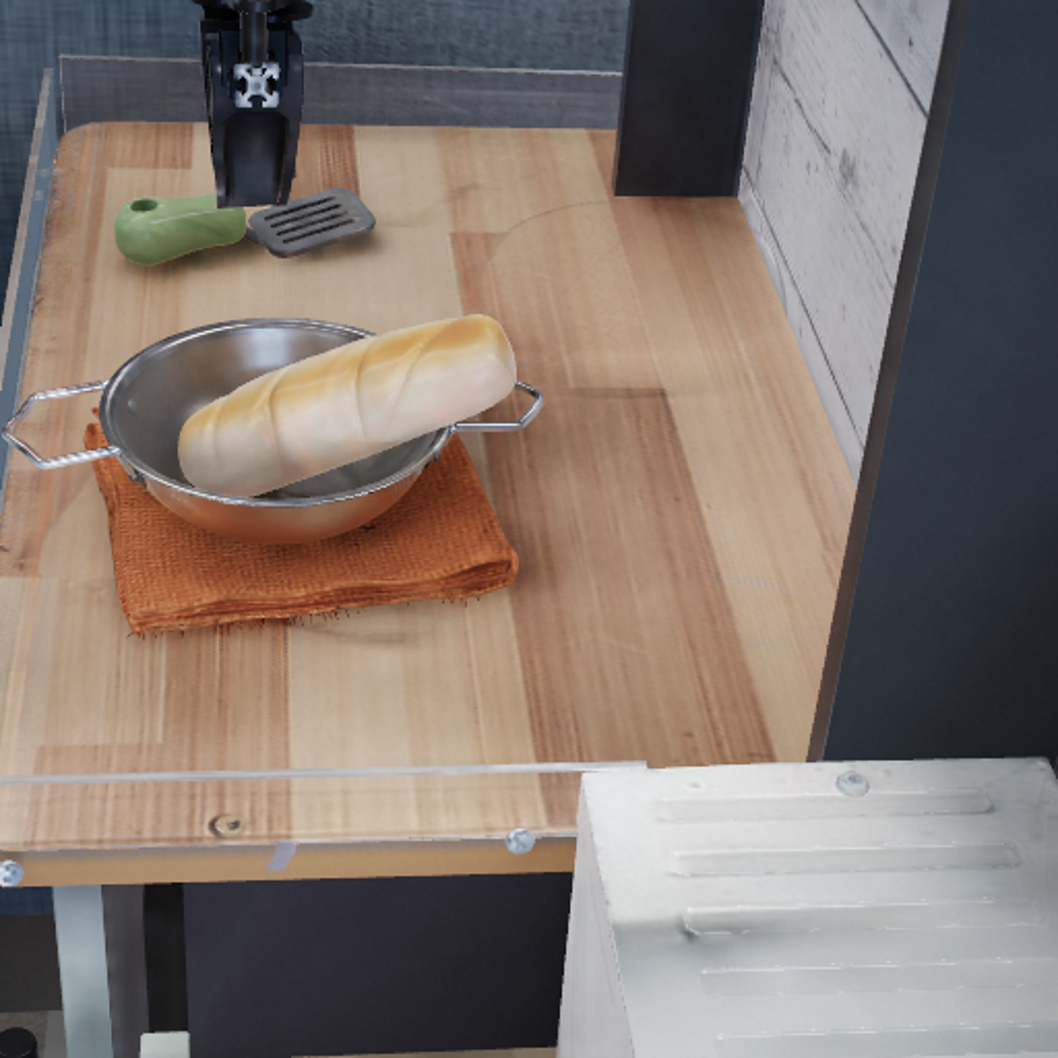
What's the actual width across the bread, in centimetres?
Around 3.1 centimetres.
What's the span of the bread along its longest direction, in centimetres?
Around 9.6 centimetres.
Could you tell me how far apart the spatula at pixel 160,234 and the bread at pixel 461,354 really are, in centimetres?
Around 18.0 centimetres.
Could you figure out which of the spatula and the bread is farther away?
The spatula.
